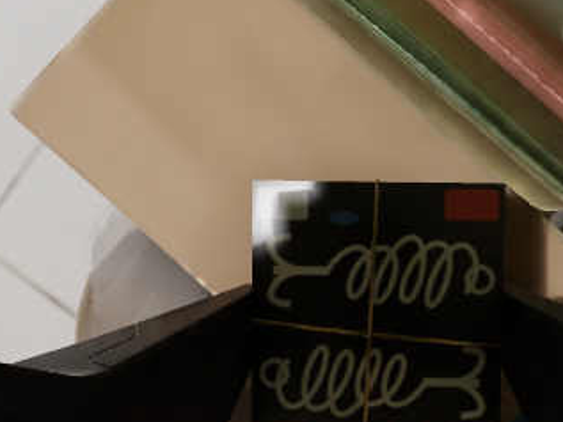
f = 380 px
Prompt: Does pixel (x=139, y=217) lie farther from the camera than pixel (x=425, y=167)?
Response: Yes.

Prompt: Does pixel (x=370, y=247) lie farther from the camera than pixel (x=208, y=54)?
Response: No.

Prompt: Does pixel (x=483, y=261) lie farther from the camera than pixel (x=515, y=410)?
Response: No.

Prompt: Distance of pixel (x=288, y=318) from the lens, in cm? A rough figure will do.
Response: 9

Prompt: So how far is pixel (x=515, y=410) from pixel (x=139, y=217), in cm? A rough figure will do.
Response: 15

